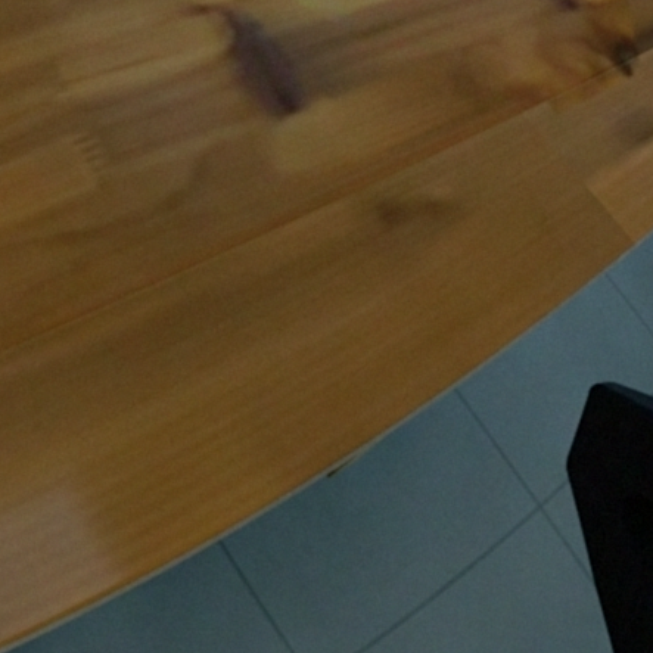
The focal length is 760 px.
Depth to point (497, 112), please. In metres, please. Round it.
0.29 m.
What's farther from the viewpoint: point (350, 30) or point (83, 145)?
Point (350, 30).
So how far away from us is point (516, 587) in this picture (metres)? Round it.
0.98 m.
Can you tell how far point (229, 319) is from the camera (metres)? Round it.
0.21 m.
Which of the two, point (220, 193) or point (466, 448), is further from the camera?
Point (466, 448).
